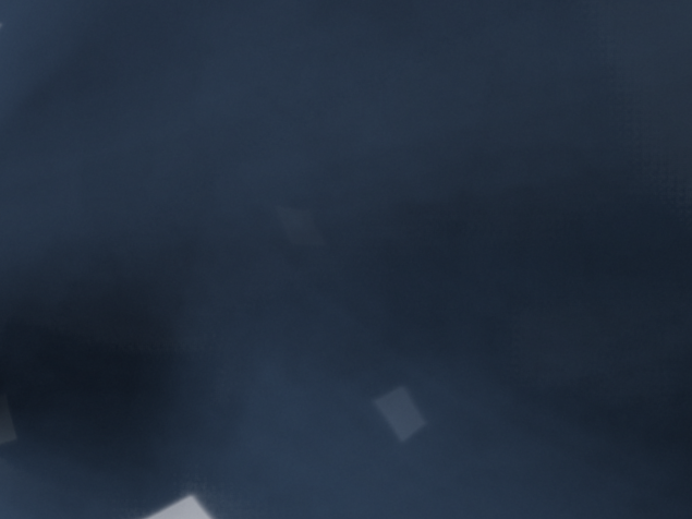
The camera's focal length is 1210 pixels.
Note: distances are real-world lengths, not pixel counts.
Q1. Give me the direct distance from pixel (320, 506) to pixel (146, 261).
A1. That's roughly 3.0 cm.

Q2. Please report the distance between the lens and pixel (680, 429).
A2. 11.8 cm.

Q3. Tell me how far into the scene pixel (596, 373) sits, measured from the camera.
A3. Pixel (596, 373) sits about 11.7 cm away.

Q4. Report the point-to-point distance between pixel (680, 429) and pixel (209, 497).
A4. About 4.7 cm.

